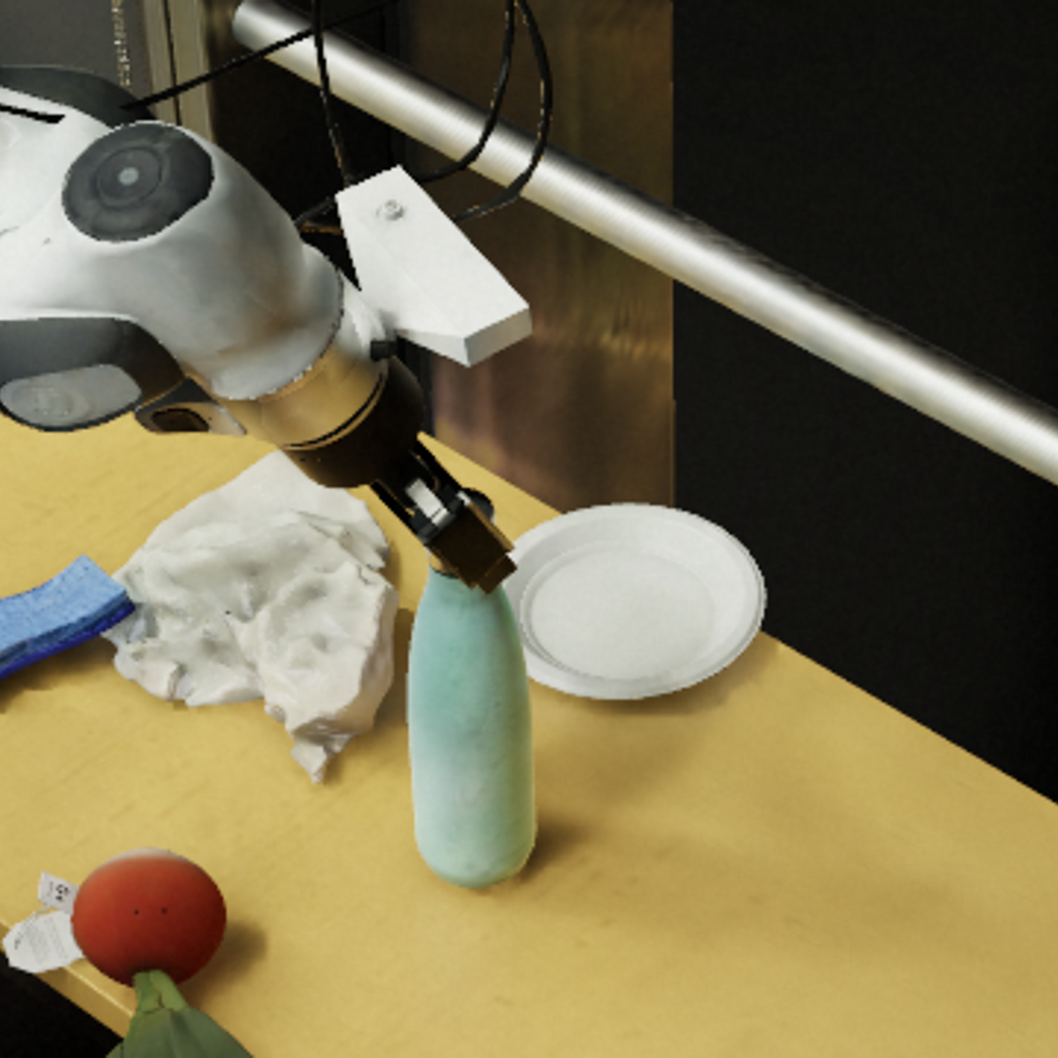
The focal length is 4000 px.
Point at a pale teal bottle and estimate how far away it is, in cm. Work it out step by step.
Pixel: (454, 721)
Edge pixels: (408, 727), (531, 727)
Size in pixels = 531 - 408 = 123 px
Real size ~ 6.7 cm
Depth = focal length * real size / size in pixels = 4000 * 6.7 / 123 = 217.9 cm
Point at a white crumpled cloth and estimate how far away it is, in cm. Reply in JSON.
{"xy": [277, 601], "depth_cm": 234.7}
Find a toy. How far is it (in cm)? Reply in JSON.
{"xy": [148, 894], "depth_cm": 215.6}
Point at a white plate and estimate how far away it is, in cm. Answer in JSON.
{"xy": [656, 615], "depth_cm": 242.1}
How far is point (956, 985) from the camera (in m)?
2.210
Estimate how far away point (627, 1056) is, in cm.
217.0
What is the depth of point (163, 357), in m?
1.886
